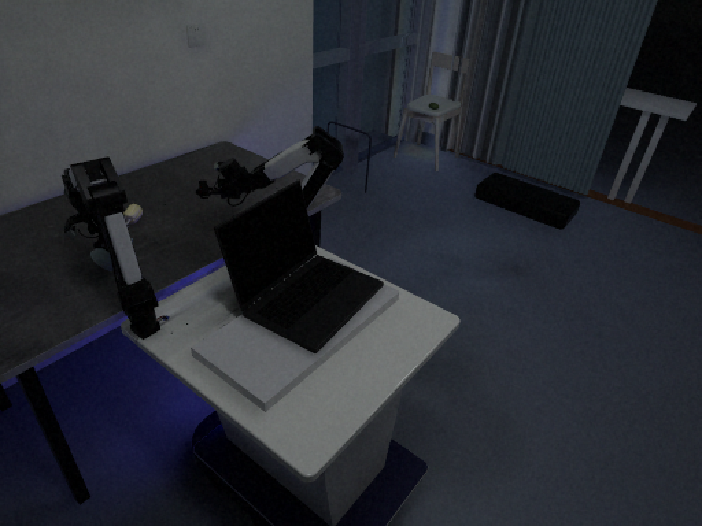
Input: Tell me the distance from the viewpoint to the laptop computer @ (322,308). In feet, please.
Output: 4.6
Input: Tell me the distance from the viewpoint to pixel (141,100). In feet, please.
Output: 6.7
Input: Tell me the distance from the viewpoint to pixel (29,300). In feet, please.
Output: 4.7
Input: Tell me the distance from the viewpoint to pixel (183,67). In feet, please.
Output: 7.0
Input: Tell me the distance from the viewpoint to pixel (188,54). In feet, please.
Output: 6.9
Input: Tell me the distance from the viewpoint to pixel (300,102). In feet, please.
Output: 9.2
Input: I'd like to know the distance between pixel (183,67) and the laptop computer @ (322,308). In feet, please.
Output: 4.5
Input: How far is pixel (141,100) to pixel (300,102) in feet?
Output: 3.2
